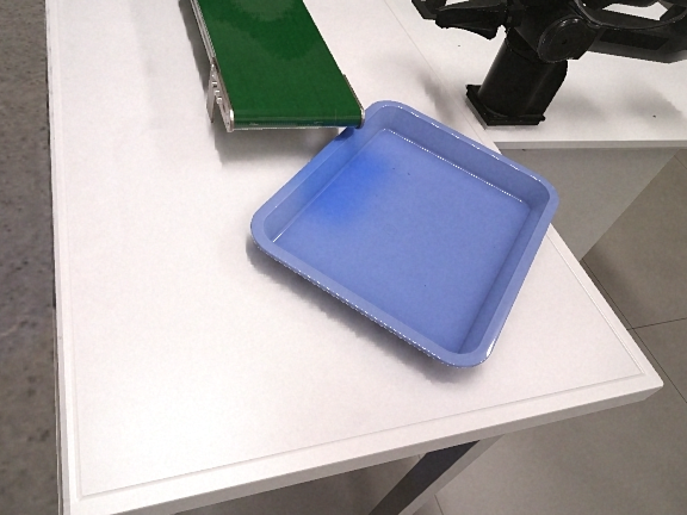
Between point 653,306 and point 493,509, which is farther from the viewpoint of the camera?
point 653,306

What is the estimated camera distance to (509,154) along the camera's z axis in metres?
1.039

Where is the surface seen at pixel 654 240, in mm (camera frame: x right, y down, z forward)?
(1050, -58, 1991)

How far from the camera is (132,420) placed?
421mm

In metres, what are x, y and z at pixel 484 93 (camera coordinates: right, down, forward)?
(0.194, -0.226, 0.798)

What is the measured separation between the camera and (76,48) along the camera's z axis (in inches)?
27.20

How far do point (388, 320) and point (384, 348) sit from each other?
0.114ft

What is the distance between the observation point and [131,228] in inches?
21.06

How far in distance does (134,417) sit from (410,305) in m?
0.272

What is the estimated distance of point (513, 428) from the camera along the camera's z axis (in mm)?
523

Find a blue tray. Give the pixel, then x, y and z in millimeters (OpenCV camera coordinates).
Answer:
[387,219], at (47, -41, 626)

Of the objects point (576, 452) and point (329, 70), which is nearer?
point (329, 70)

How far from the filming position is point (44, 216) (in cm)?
40.0

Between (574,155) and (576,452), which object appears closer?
(574,155)

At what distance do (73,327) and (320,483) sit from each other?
845mm

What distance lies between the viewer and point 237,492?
422 millimetres

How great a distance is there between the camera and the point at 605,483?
1346 mm

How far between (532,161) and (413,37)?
1.105 feet
